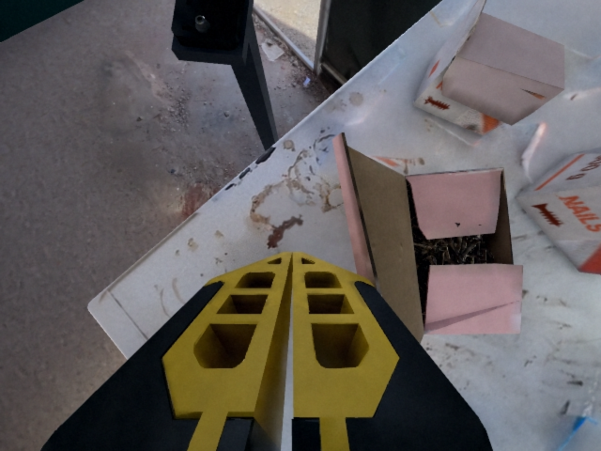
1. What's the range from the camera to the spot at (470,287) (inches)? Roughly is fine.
About 5 inches.
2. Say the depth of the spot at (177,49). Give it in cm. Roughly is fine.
About 19 centimetres.
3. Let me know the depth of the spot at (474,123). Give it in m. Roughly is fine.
About 0.19 metres.
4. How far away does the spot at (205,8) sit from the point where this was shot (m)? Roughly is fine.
About 0.19 metres.
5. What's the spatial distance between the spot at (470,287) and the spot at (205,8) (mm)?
About 365 millimetres.
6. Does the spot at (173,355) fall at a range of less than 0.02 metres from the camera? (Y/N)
N.
